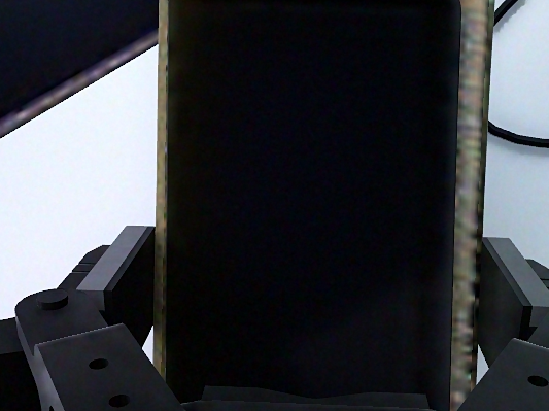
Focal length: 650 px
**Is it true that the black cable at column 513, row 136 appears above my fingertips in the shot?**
yes

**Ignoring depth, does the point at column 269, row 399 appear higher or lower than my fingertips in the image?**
lower

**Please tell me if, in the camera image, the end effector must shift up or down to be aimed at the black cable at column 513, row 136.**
up

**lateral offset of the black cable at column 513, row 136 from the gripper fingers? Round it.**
right 6 centimeters

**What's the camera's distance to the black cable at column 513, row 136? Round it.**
about 21 centimeters

